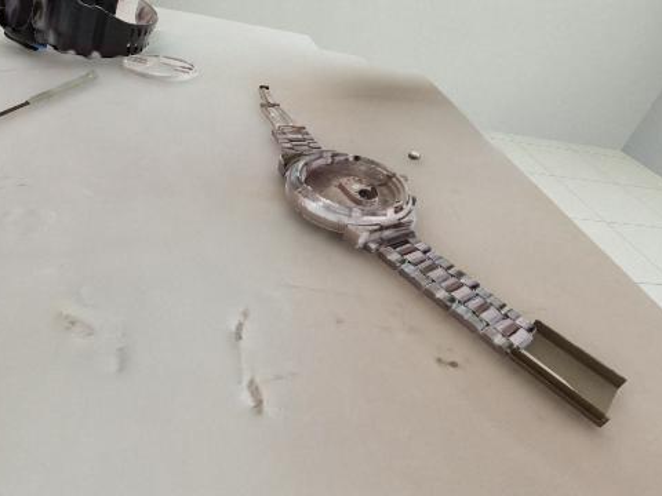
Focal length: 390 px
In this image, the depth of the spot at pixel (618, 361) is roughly 0.116 m.
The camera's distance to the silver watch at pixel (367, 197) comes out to 0.154 m.
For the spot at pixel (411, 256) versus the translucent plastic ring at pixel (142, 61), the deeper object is the translucent plastic ring at pixel (142, 61).
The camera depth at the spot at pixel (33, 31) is 0.207 m.
